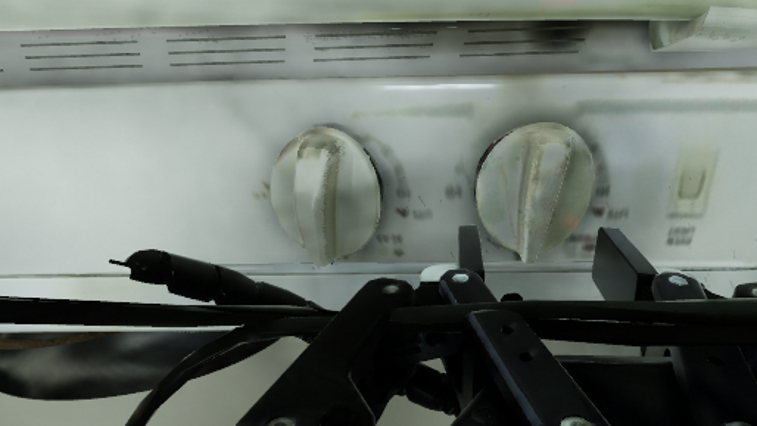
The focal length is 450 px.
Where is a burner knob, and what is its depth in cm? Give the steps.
Location: (533, 168)
Edges: (487, 232), (581, 138)
Size in pixels = √((581 − 487)² + (232 − 138)²) = 133 px
True size ≈ 5.5 cm
Distance from the camera = focal length × true size ÷ size in pixels = 450 × 5.5 ÷ 133 = 18.6 cm
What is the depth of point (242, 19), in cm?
14.1
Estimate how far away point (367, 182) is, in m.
0.187
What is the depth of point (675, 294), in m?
0.114
